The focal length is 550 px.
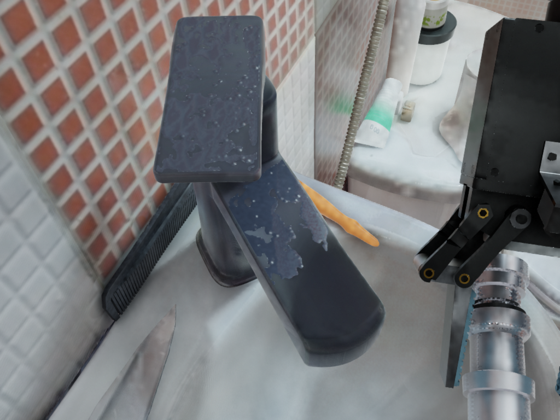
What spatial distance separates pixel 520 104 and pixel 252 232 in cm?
16.1

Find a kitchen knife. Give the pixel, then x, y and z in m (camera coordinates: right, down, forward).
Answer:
(130,403), at (-0.097, 0.126, 0.357)

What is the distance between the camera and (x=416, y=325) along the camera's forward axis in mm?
447

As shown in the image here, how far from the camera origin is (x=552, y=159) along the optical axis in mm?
294

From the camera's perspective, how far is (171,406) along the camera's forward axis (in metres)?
0.36

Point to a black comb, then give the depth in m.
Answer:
(161,224), 0.408 m

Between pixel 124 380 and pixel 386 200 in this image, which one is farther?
pixel 386 200

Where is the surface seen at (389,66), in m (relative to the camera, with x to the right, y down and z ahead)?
(0.191, -0.250, 0.958)

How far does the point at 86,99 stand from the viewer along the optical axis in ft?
0.98

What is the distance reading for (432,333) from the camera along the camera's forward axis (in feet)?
1.45

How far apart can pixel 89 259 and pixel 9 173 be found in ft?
0.32

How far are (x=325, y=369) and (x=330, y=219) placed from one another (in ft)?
0.44

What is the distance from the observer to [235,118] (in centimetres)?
24.8

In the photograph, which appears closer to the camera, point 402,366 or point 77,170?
point 77,170

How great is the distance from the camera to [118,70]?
31.7 cm

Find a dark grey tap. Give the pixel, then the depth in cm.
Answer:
[313, 283], 27.5 cm

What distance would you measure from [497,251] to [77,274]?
0.25 m

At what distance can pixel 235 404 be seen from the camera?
0.44 metres

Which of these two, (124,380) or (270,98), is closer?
(270,98)

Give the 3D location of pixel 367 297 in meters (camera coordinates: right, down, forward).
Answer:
(0.043, 0.043, 0.268)
